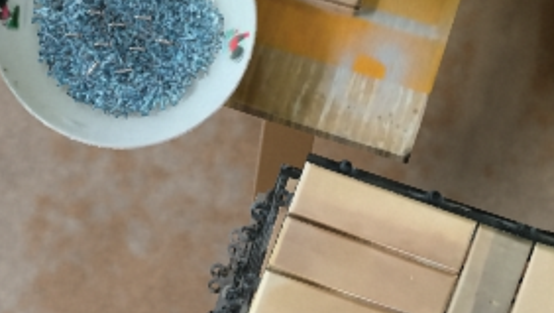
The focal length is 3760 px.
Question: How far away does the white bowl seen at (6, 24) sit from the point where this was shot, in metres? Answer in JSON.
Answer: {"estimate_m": 3.12}

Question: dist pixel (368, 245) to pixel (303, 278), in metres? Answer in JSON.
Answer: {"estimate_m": 0.06}

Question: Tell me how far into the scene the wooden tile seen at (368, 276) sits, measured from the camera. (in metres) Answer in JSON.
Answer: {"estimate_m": 3.04}

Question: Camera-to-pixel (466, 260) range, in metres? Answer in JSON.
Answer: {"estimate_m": 3.05}

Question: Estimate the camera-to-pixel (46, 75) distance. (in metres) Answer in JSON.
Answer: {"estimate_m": 3.12}

